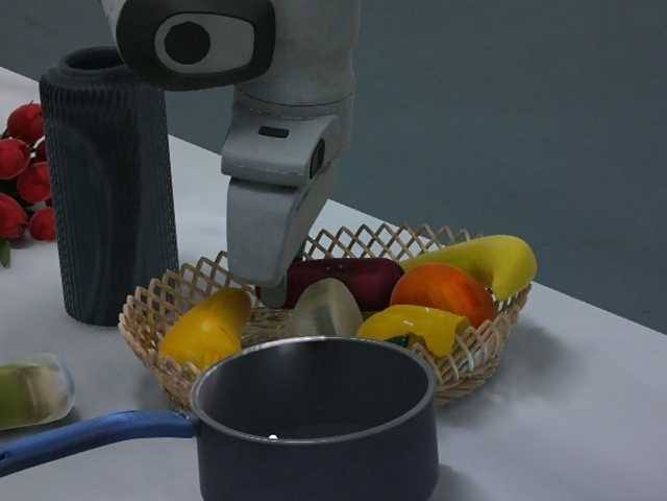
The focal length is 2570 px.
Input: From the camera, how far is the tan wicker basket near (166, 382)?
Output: 1.84 m
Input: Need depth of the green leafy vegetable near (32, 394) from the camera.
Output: 1.85 m
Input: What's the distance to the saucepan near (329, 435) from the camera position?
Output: 1.79 m
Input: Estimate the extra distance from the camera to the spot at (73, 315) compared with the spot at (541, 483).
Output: 0.30 m
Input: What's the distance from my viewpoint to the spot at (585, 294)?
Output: 3.88 m
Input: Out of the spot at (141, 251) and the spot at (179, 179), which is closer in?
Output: the spot at (141, 251)
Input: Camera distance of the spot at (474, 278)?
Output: 1.92 m
